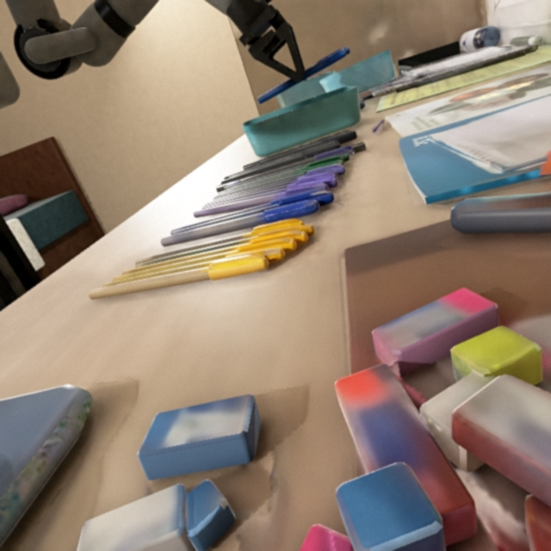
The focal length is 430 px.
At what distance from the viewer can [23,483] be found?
134 millimetres

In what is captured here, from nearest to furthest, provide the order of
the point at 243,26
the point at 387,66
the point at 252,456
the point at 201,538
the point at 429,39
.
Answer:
the point at 201,538
the point at 252,456
the point at 243,26
the point at 387,66
the point at 429,39

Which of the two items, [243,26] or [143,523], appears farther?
[243,26]

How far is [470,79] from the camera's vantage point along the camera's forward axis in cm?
65.1

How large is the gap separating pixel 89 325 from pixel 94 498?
0.146m

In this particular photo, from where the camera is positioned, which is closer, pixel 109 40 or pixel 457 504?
pixel 457 504

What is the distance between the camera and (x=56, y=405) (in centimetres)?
16.3

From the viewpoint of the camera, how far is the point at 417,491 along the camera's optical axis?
0.246 feet

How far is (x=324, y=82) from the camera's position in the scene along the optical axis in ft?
2.940

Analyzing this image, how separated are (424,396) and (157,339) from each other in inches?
5.50

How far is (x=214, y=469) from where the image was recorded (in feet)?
0.418

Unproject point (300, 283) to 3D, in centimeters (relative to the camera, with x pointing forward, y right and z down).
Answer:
(22.1, 1.3, 0.4)

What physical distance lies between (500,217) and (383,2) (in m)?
1.121

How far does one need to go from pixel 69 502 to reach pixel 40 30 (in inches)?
29.52

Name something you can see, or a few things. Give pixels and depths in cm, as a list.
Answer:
- turquoise plastic container (300, 118): 59.9 cm
- yellow pen (240, 267): 24.8 cm
- eraser (172, 453): 12.5 cm

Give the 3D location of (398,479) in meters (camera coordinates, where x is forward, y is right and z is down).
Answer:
(0.078, 0.022, 0.037)

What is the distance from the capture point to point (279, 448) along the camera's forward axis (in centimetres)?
12.7

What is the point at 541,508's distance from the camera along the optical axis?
0.248 ft
